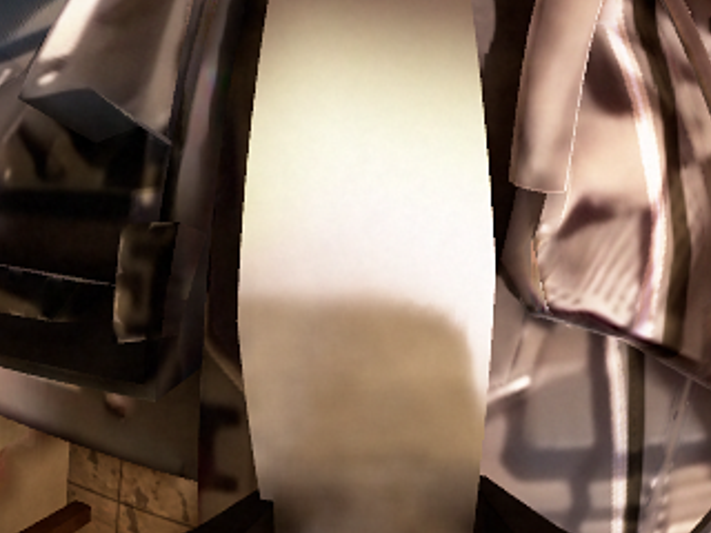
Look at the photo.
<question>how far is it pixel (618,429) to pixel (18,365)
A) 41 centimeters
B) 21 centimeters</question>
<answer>B) 21 centimeters</answer>
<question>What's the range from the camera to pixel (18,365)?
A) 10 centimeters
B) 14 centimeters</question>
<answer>B) 14 centimeters</answer>
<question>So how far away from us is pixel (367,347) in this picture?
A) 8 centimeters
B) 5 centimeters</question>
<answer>A) 8 centimeters</answer>
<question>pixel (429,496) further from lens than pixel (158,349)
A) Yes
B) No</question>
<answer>B) No</answer>
